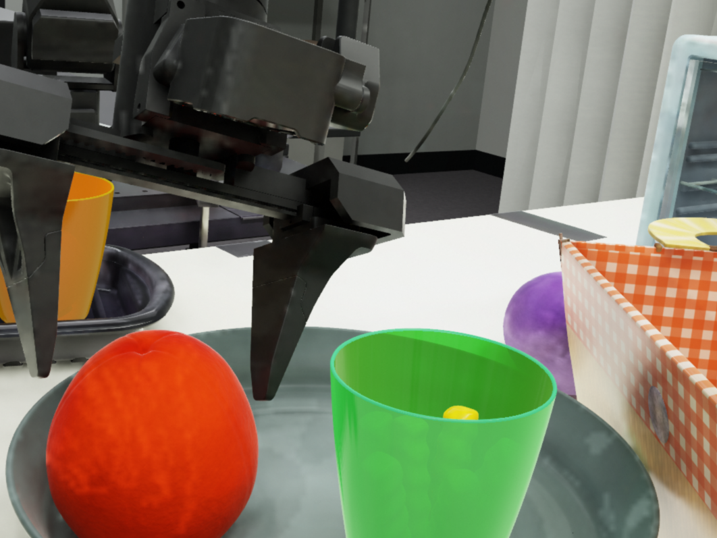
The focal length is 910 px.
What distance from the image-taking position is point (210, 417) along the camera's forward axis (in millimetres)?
310

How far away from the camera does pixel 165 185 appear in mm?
354

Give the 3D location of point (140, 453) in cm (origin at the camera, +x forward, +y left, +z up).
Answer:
(29.6, 7.1, -6.0)

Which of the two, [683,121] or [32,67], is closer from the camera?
[683,121]

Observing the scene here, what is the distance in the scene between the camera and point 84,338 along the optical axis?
497 millimetres

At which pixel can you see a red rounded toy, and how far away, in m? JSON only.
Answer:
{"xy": [150, 438], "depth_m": 0.297}

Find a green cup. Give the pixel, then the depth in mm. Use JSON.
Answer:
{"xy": [452, 482], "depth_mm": 285}

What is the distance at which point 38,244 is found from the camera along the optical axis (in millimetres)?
313

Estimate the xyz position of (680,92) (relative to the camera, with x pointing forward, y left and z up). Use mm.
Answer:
(575, -203, 111)

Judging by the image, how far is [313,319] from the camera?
0.601 metres

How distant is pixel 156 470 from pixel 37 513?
58 millimetres

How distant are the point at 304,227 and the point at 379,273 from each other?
1.087ft

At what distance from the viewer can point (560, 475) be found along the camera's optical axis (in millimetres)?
413

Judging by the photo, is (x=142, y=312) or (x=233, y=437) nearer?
(x=233, y=437)

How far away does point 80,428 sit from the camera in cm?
30.3

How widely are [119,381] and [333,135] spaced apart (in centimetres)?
95.0

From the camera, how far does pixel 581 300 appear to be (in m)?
0.434

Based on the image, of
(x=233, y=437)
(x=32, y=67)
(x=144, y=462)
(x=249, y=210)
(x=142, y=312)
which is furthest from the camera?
(x=32, y=67)

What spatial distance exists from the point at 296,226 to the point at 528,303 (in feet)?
0.596
